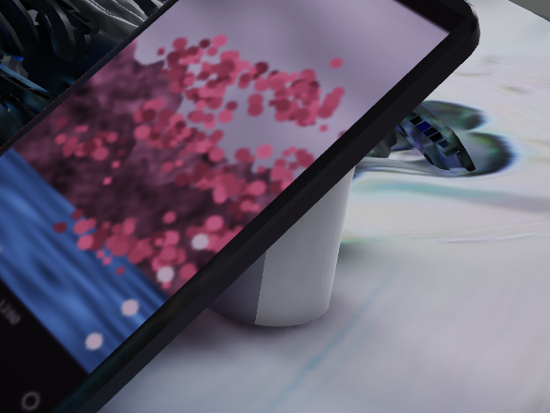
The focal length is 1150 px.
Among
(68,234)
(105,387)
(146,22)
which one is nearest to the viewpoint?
(105,387)

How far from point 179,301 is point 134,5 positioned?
0.395 metres

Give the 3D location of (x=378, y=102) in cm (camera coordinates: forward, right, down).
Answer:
(27.2, 2.5, -2.5)

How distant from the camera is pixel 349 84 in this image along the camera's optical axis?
277mm

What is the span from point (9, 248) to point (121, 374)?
4.7 cm

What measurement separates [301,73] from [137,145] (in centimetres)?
4.4

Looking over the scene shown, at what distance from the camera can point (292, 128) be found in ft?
0.899

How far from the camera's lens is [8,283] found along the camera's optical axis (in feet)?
0.892

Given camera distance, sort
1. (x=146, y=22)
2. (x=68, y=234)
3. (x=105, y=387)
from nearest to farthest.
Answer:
(x=105, y=387) < (x=68, y=234) < (x=146, y=22)

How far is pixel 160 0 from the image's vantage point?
694 mm

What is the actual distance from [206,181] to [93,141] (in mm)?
35

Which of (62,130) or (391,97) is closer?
(391,97)

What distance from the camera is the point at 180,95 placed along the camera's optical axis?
28.9 cm

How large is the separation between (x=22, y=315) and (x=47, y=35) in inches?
7.30

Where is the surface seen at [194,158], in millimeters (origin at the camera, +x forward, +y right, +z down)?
(277, -20, -12)

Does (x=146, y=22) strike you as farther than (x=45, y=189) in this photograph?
Yes

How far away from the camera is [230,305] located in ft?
1.112

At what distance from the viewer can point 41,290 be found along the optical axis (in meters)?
0.268

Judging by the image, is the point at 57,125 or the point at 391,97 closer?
the point at 391,97

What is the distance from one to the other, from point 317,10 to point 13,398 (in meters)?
0.121

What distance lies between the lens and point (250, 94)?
283mm

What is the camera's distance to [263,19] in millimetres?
295

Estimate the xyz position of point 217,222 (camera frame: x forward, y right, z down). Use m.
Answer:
(0.266, -0.013, 0.004)
